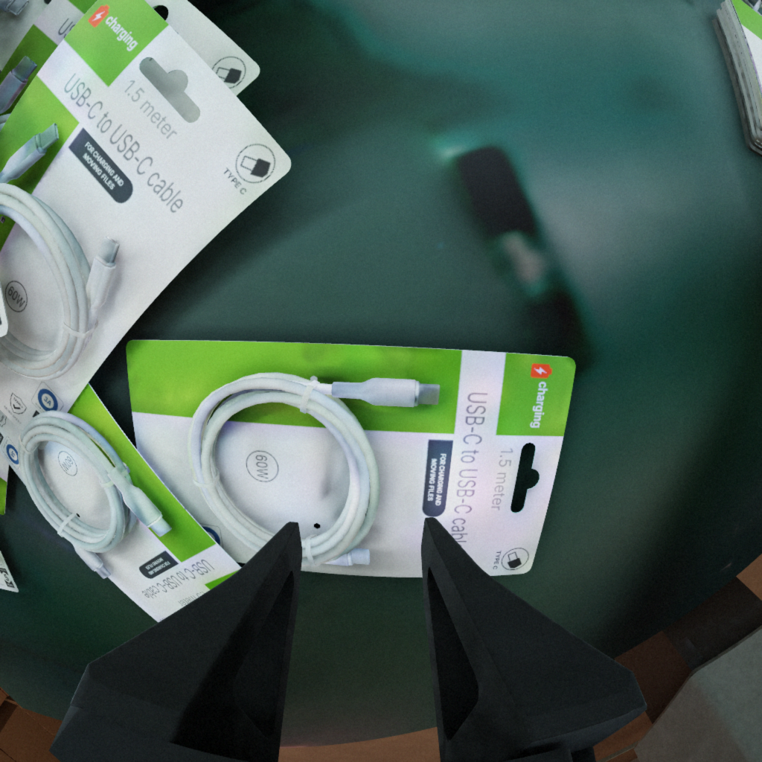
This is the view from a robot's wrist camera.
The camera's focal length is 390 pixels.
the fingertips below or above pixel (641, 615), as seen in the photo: above
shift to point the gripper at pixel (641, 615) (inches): 7.4 to the right, 5.5 down
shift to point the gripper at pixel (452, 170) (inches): 1.3 to the right, 4.3 up
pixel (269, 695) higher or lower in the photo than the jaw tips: lower
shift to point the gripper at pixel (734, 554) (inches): 11.0 to the right, 4.4 down
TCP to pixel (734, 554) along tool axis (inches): 1.3
